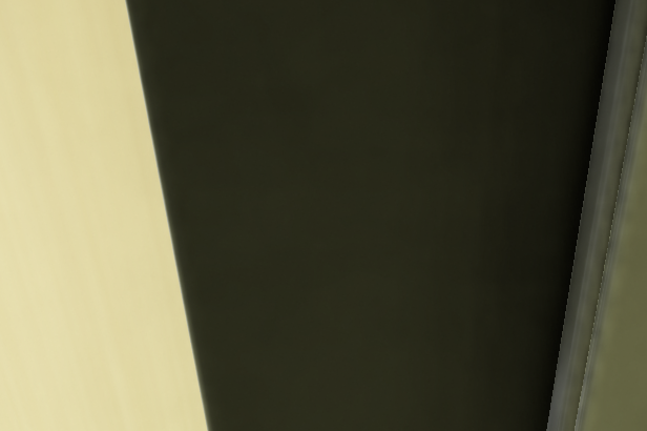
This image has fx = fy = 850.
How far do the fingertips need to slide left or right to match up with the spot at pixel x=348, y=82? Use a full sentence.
Measured sideways from the fingers, the position of the spot at pixel x=348, y=82 is 0.2 inches right.
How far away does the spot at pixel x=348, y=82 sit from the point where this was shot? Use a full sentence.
The camera is separated from the spot at pixel x=348, y=82 by 6.2 inches.
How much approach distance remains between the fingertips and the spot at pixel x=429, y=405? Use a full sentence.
Along the gripper's pointing direction, the spot at pixel x=429, y=405 lies ahead of the fingertips by 2.1 inches.
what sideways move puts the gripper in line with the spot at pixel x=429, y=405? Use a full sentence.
I need to move sideways to line up with the spot at pixel x=429, y=405, and the move is 1.0 inches right.
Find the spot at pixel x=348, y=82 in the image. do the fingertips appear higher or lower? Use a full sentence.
In the image, the fingertips appear lower than the spot at pixel x=348, y=82.
